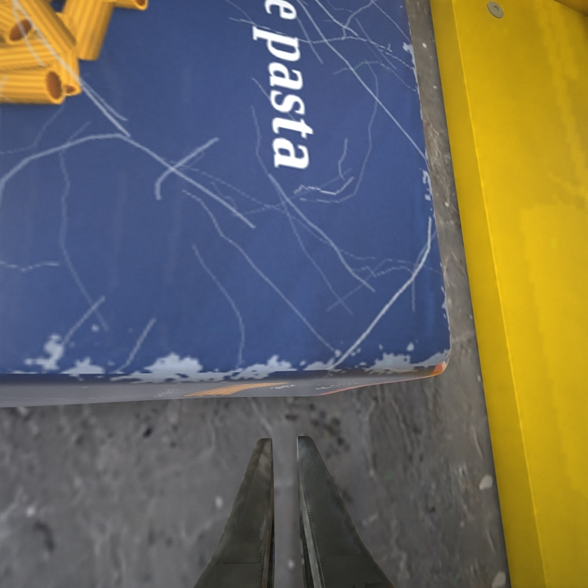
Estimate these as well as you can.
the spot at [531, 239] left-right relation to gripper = right
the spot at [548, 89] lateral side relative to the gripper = right
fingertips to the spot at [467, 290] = 12 centimetres
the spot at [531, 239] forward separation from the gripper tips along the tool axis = 10 centimetres
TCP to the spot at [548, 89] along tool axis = 18 centimetres
